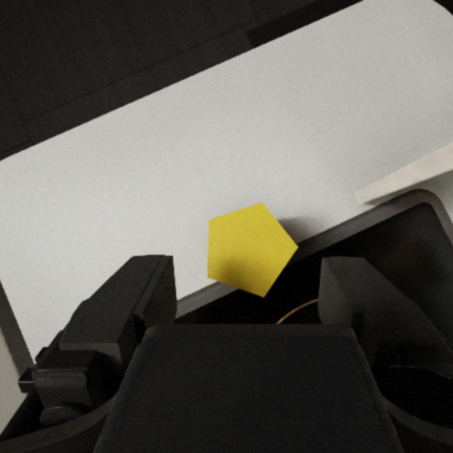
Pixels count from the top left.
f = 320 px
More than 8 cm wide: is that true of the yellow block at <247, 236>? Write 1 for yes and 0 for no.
0
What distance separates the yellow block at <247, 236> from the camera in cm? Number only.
13.7
